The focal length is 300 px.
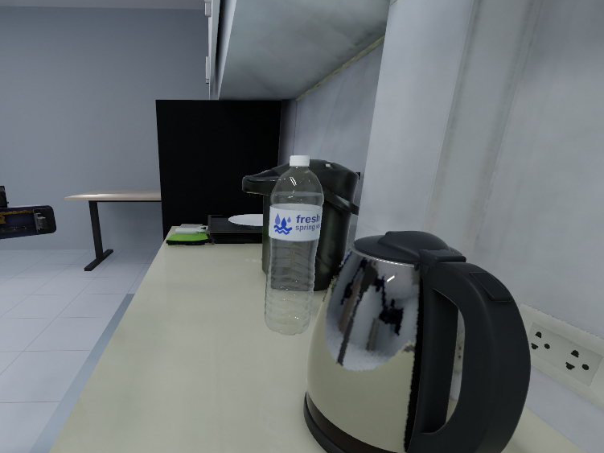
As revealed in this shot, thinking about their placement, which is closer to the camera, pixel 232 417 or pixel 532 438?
pixel 232 417

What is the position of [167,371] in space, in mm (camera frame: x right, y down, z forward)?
(-215, 224, 391)

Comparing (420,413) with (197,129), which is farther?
(197,129)

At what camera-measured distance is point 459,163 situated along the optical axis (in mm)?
533

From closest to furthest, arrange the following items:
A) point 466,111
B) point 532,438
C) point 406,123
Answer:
point 532,438
point 466,111
point 406,123

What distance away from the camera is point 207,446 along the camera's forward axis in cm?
29.1

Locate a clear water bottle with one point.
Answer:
(299, 183)

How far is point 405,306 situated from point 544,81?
1.217 ft

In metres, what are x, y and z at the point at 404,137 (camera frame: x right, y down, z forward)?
(0.135, -0.138, 0.598)

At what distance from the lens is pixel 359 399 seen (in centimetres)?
29.3

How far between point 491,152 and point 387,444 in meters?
0.43

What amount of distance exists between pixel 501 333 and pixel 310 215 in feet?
1.03

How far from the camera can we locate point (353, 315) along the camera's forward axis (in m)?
0.30

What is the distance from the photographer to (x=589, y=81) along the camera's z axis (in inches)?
18.04

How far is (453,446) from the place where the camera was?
24.8 cm

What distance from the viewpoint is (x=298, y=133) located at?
1470 mm

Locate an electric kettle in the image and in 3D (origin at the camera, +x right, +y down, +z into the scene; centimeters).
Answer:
(382,357), at (5.7, 12.1, 28.8)

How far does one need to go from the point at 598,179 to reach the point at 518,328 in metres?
0.28

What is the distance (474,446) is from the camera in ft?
0.77
